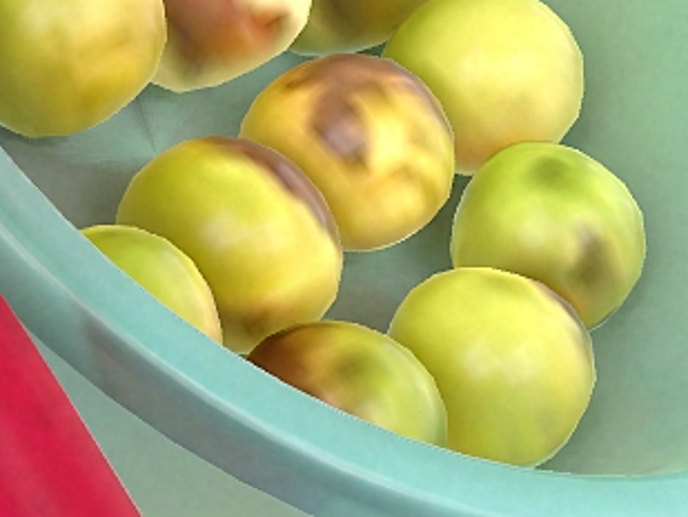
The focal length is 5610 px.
What's the depth to the surface at (x=23, y=67) in centimetres? Number only.
Answer:
108.5
Could you estimate how far the surface at (x=568, y=228) is from the camera in centimetres? Number only.
Answer:
112.7
The large jujube at (x=72, y=12) — depth in centimetres? Number only.
Answer:
108.4
Give the depth of the surface at (x=177, y=101) relative to the camera. [centimetres] Number only.
Answer:
113.8
